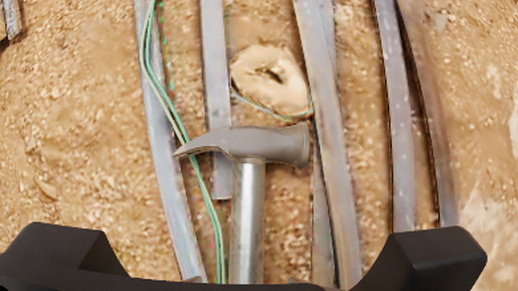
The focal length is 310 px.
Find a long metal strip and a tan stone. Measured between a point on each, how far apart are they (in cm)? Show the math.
Long metal strip: at (401, 202), depth ≈ 20.4 cm
Tan stone: at (276, 81), depth ≈ 21.0 cm
Difference in the image plane ≈ 12.6 cm
Depth difference = 21.0 − 20.4 = 0.6 cm
Distance = √(difference in the image plane² + depth difference²) = √(12.6² + 0.6²) = 12.6 cm
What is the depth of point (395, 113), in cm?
21.2
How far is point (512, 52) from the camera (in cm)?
22.6
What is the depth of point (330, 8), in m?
0.218
